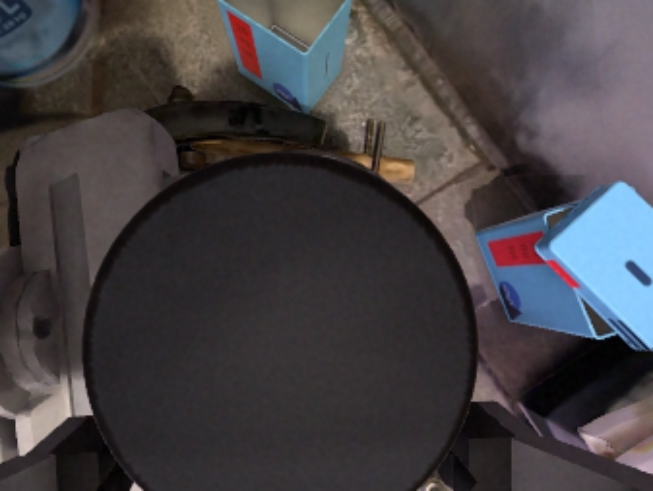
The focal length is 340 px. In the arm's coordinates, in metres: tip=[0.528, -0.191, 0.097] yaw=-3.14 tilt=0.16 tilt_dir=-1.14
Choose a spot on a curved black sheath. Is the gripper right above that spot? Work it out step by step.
Curved black sheath: pixel (200, 117)
Going straight down, the gripper lands at: (286, 417)
Gap right in the picture ≈ -0.111 m
Gap up in the picture ≈ 0.236 m
Picture right, in the arm's axes = (cos(yaw), sin(yaw)) = (cos(-3.14), sin(-3.14)) = (-1.000, -0.002)
Picture up, in the arm's axes = (-sin(yaw), cos(yaw)) = (0.002, -1.000)
Move = gap right * picture right + gap up * picture up = -0.111 * (-1.000, -0.002) + 0.236 * (0.002, -1.000) = (0.111, -0.236) m
Target = tip + move = (0.528, -0.191) + (0.111, -0.236) = (0.639, -0.427) m
Distance to move = sqrt(0.111^2 + (-0.236)^2) = 0.261 m
Lined up (within 0.02 m)? 0.261 >= 0.02, so no
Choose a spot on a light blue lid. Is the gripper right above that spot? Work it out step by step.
Light blue lid: pixel (634, 249)
Going straight down, the gripper lands at: (286, 417)
Gap right in the picture ≈ 0.268 m
Gap up in the picture ≈ 0.054 m
Picture right, in the arm's axes = (cos(yaw), sin(yaw)) = (cos(-3.14), sin(-3.14)) = (-1.000, -0.002)
Picture up, in the arm's axes = (-sin(yaw), cos(yaw)) = (0.002, -1.000)
Move = gap right * picture right + gap up * picture up = 0.268 * (-1.000, -0.002) + 0.054 * (0.002, -1.000) = (-0.268, -0.055) m
Target = tip + move = (0.528, -0.191) + (-0.268, -0.055) = (0.260, -0.246) m
Distance to move = sqrt((-0.268)^2 + (-0.055)^2) = 0.274 m
Lined up (within 0.02 m)? 0.274 >= 0.02, so no
